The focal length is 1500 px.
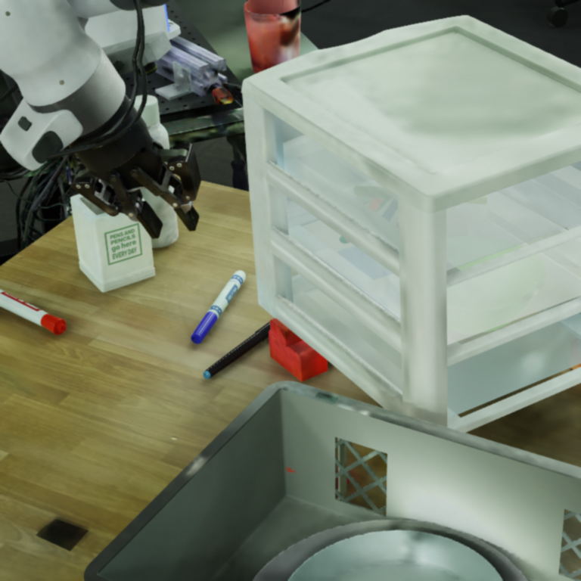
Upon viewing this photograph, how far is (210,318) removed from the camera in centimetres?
162.2

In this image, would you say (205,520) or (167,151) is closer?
(205,520)

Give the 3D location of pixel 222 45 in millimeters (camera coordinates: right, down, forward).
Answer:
(-104, -370, 2268)

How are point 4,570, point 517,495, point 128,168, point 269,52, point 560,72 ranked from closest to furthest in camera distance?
point 517,495 < point 4,570 < point 560,72 < point 128,168 < point 269,52

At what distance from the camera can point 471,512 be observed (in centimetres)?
126.5

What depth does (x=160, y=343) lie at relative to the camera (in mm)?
1609

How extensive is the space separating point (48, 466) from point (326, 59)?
0.48m

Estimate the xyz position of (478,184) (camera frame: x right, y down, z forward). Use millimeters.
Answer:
(155, -87, 1236)

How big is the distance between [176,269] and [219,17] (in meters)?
0.75

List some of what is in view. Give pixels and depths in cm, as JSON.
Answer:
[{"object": "red white marker", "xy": [17, 308], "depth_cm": 166.0}, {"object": "black marker", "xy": [240, 349], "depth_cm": 157.2}]

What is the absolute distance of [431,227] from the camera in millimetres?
1230

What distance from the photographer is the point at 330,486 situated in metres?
1.34

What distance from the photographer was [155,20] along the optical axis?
2.08m

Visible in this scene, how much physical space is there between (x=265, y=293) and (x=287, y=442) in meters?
0.24

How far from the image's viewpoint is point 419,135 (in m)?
1.32

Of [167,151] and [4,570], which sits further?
[167,151]

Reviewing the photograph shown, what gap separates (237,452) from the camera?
1277mm

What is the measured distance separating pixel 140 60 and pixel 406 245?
319 millimetres
